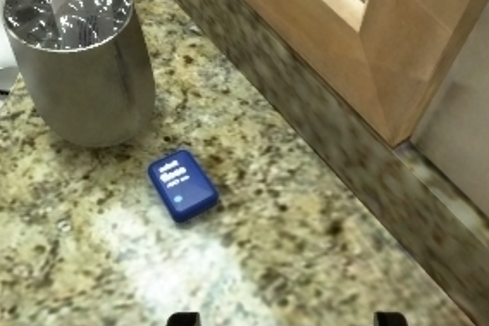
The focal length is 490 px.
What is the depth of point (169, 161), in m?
0.37
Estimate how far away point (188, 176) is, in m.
0.37
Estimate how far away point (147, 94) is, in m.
0.36
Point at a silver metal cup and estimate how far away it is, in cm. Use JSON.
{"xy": [105, 92], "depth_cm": 32.5}
